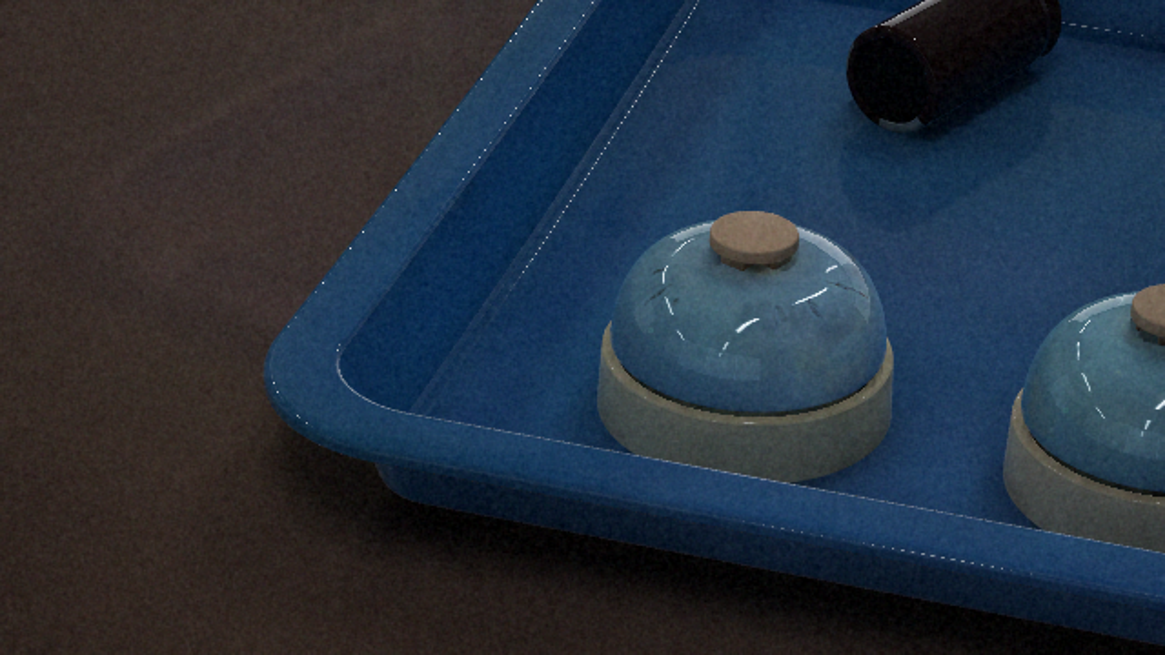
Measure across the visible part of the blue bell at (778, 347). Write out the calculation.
True size ≈ 6.4 cm
Edges: (611, 317), (893, 369)
Size in the image = √((893 − 611)² + (369 − 317)²) = 287 px
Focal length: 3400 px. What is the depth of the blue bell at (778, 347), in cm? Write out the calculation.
Depth = focal length × true size ÷ size in the image = 3400 × 6.4 ÷ 287 = 75.8 cm
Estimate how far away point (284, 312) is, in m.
0.808
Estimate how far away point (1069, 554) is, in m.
0.670
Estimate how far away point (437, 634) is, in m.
0.695
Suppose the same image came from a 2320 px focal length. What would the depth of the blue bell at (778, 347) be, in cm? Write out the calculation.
Depth = focal length × true size ÷ size in the image = 2320 × 6.4 ÷ 287 = 51.7 cm
